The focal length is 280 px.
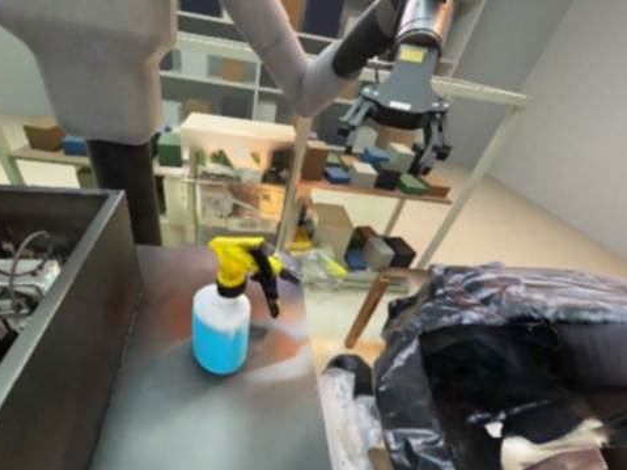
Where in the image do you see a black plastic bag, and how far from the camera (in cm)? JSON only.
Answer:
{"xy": [584, 338], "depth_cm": 26.3}

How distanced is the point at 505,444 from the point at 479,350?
0.110 metres

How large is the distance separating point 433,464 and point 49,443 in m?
0.287

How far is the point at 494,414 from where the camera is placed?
288mm

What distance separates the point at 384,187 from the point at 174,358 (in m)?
1.170

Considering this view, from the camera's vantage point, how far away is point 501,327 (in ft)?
0.866

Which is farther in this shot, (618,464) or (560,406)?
(618,464)

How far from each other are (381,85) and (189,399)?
0.431 meters

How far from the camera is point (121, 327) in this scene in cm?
33.1

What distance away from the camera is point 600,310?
0.258 m

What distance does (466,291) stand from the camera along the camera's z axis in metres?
0.290

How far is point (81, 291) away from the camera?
0.743 feet

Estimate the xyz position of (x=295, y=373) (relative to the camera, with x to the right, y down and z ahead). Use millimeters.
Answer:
(-33, 200, 389)

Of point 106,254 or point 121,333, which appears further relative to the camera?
point 121,333

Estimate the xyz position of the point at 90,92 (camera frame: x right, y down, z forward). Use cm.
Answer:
(-40.1, -25.2, 44.2)

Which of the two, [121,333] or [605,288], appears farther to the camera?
[121,333]

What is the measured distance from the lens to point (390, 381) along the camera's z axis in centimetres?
26.1

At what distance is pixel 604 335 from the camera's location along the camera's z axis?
264 mm
